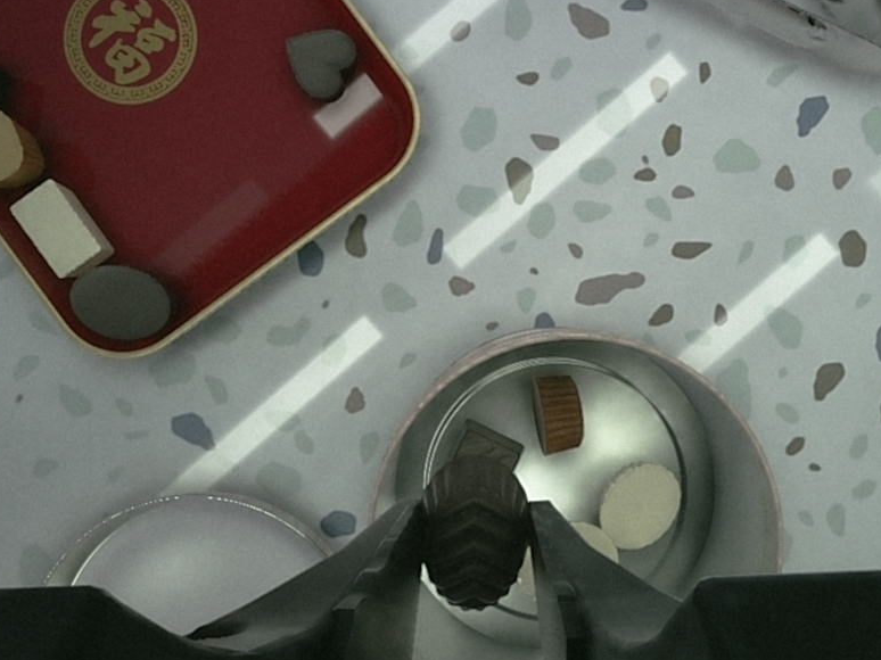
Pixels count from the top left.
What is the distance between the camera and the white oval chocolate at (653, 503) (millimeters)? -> The camera is 232 millimeters from the white oval chocolate at (653, 503).
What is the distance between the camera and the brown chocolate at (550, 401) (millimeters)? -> The camera is 228 millimeters from the brown chocolate at (550, 401).
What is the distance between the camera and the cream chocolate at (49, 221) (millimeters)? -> The camera is 240 millimeters from the cream chocolate at (49, 221).
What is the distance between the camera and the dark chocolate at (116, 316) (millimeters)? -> The camera is 238 millimeters from the dark chocolate at (116, 316).
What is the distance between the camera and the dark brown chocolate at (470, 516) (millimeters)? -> The camera is 133 millimeters from the dark brown chocolate at (470, 516).
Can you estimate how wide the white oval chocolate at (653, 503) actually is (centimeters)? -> About 2.9 centimeters.
